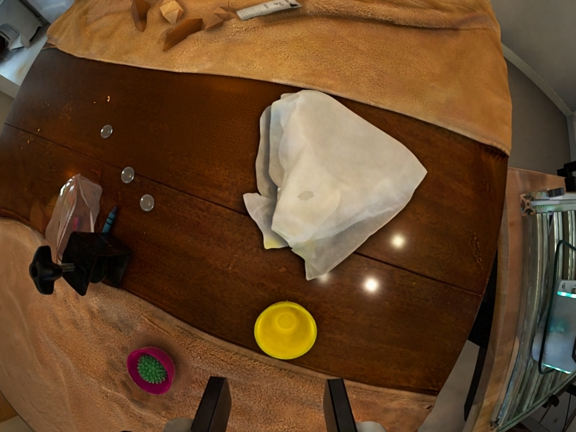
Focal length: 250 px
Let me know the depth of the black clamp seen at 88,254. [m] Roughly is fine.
0.19 m
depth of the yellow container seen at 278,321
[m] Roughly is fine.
0.25 m
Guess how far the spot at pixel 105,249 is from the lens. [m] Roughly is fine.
0.21 m
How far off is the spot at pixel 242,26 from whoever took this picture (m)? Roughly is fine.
0.26 m
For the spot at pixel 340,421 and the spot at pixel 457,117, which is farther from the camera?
the spot at pixel 457,117
